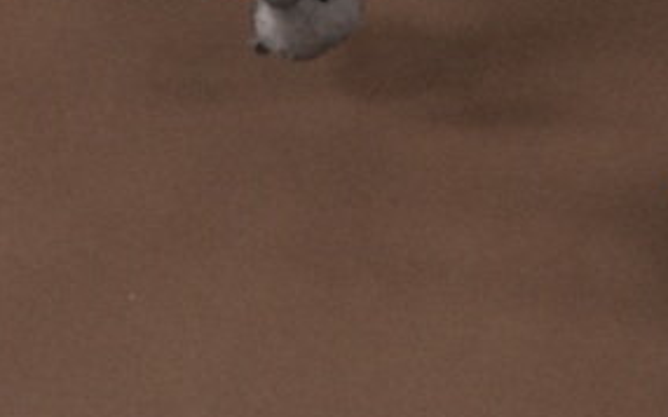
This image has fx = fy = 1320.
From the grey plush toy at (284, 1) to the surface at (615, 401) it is 16 inches.
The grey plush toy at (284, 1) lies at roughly 42 inches from the camera.
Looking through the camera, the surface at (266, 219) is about 44 inches away.
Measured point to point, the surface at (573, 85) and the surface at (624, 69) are 2 inches apart.
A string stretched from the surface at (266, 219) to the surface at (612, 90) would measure 12 inches.
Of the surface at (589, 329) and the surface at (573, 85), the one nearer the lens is the surface at (589, 329).
